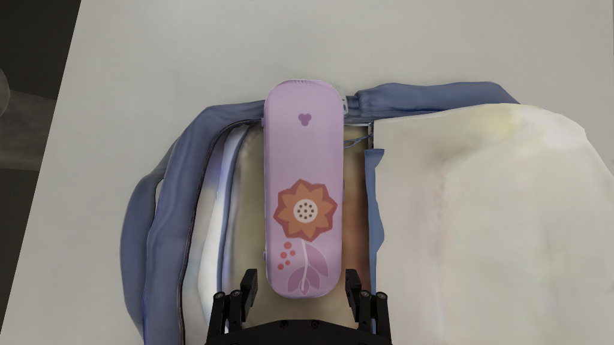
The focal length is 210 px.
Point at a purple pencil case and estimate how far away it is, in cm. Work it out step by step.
Pixel: (312, 146)
Endpoints: (302, 79), (304, 298)
Size in pixels = sqrt((304 - 302)^2 + (298 - 79)^2) = 219 px
True size: about 21.9 cm
Distance from the camera = focal length * true size / size in pixels = 210 * 21.9 / 219 = 21.0 cm
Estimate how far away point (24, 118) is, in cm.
42.3
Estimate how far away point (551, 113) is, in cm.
17.7
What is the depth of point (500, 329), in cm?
16.2
